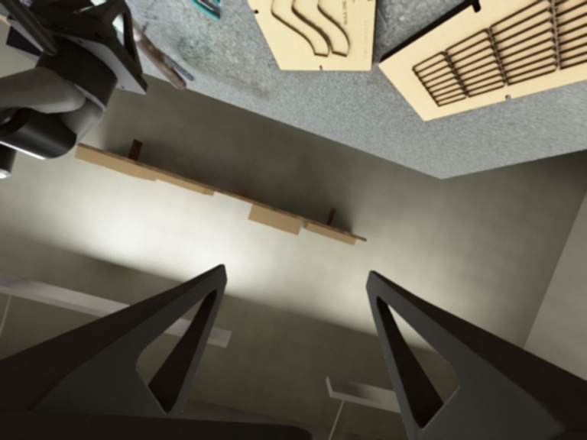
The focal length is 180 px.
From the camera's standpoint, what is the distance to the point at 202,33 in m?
0.47

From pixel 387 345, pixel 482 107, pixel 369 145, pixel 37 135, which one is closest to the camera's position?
pixel 387 345

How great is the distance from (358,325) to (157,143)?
1.97 meters

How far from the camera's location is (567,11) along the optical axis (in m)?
0.22

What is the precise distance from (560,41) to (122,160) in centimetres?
154.6

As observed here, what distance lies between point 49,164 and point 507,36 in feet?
6.86

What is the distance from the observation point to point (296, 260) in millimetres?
1322

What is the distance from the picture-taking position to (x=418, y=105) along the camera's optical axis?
17.36 inches

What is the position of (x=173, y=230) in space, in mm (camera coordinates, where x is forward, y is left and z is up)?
(1235, 837, -72)

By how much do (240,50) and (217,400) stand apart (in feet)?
6.79

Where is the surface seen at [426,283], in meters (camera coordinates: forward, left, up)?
(1.422, -1.068, -0.505)

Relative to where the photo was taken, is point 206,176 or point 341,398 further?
point 206,176

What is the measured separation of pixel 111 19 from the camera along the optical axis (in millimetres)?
213

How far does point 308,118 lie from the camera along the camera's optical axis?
704 mm

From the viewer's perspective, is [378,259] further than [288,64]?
Yes

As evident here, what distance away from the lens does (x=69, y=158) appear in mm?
1151

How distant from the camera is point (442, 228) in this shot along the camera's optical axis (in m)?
1.40

